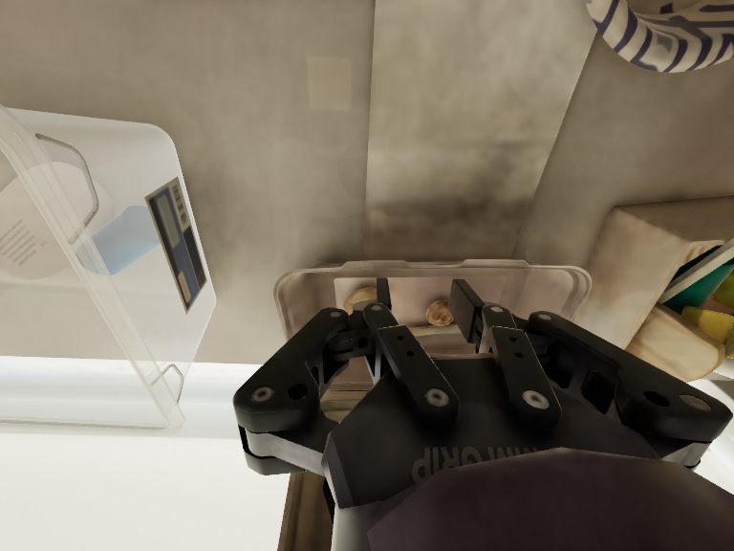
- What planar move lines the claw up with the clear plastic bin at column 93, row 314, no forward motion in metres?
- 0.283 m to the left, 0.050 m down
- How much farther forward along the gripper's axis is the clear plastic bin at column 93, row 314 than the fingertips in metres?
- approx. 0.057 m
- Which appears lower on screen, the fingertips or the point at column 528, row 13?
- the fingertips
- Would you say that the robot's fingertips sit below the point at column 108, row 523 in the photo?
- no
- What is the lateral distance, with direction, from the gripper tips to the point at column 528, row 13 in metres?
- 0.056 m to the right
